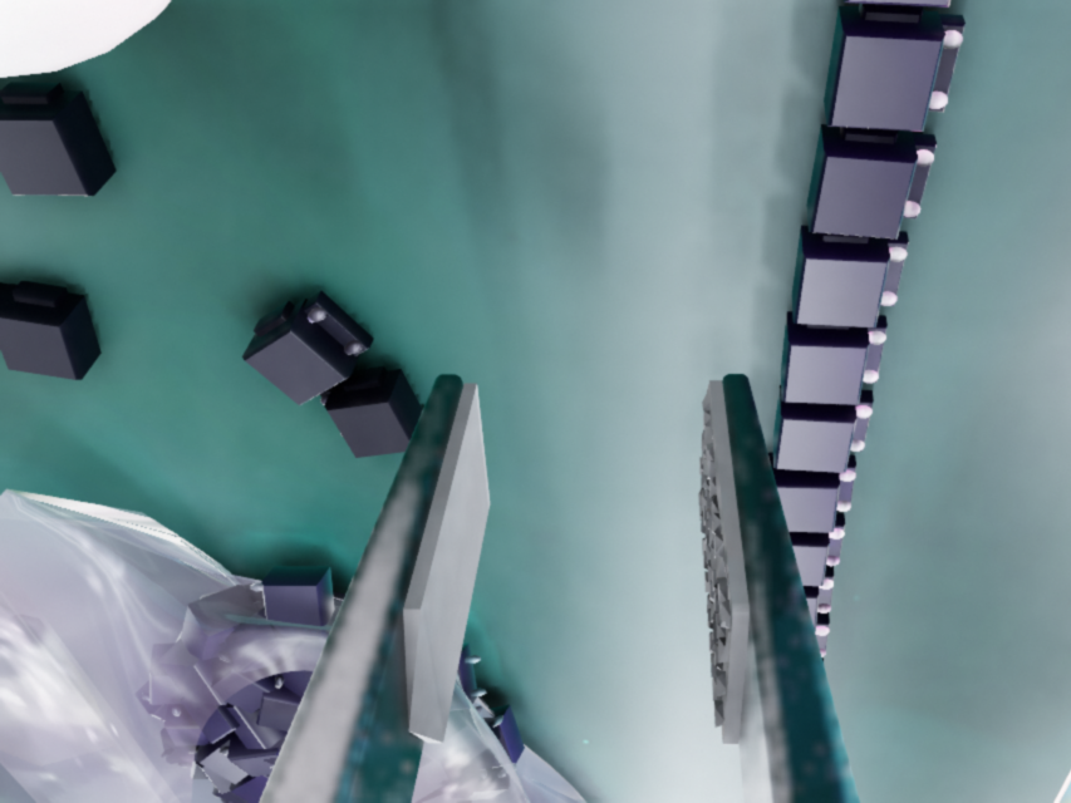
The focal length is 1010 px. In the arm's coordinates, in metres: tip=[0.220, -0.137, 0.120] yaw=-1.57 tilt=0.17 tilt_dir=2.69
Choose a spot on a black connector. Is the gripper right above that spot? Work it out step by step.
Black connector: pixel (880, 182)
Spot straight below the gripper: (618, 291)
Offset right in the picture ≈ 0.044 m
Offset up in the picture ≈ 0.032 m
Picture right, in the arm's axes = (cos(yaw), sin(yaw)) = (cos(-1.57), sin(-1.57)) = (0.001, -1.000)
Picture up, in the arm's axes = (-sin(yaw), cos(yaw)) = (1.000, 0.001)
Move = offset right * picture right + offset up * picture up = 0.044 * (0.001, -1.000) + 0.032 * (1.000, 0.001) = (0.032, -0.044) m
Target = tip + move = (0.220, -0.137) + (0.032, -0.044) = (0.252, -0.181) m
Distance to move = sqrt(0.032^2 + (-0.044)^2) = 0.054 m
Lined up (within 0.02 m)? 0.054 >= 0.02, so no
